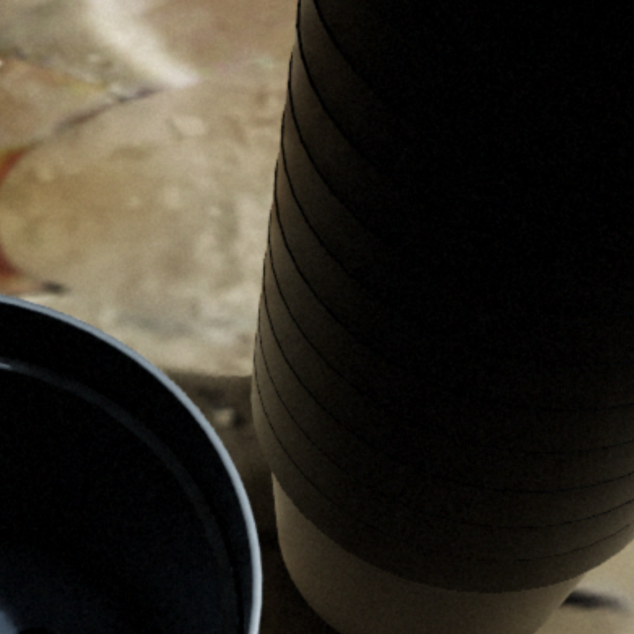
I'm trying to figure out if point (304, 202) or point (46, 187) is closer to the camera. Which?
point (304, 202)
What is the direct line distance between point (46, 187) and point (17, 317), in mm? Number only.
353
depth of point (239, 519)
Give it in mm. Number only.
329
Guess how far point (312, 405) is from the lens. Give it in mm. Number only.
439
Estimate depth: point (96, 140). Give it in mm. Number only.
718
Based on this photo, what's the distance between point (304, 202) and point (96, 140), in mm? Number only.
338
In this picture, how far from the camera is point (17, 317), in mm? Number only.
352
